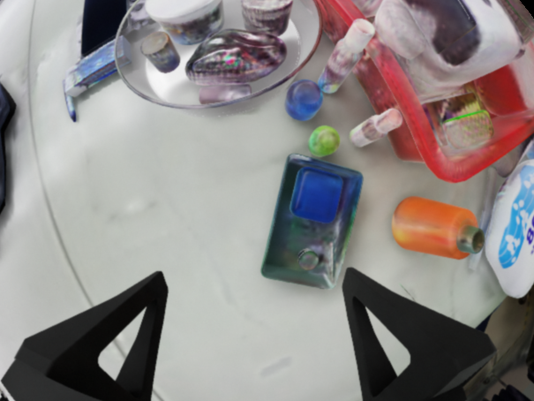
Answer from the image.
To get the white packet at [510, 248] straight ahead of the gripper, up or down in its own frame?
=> Move down.
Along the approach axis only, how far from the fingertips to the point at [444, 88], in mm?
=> Still 80 mm.
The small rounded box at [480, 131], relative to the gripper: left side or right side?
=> I'm going with right.
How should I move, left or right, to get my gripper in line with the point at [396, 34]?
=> Right for the point at [396, 34].
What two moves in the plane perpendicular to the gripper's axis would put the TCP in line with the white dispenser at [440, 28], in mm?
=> It's 117 mm right and 146 mm up in the gripper's frame.
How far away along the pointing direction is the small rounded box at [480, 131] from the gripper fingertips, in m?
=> About 0.067 m, forward only.
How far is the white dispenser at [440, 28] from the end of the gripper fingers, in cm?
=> Looks like 19.2 cm.
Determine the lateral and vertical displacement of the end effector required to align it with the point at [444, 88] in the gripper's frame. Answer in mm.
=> To line the gripper up with the point at [444, 88] in its own frame, it should move 155 mm right and 111 mm up.
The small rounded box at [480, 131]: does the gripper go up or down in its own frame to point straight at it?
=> Move up.
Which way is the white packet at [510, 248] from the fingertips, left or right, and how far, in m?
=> About 0.335 m right, I think.
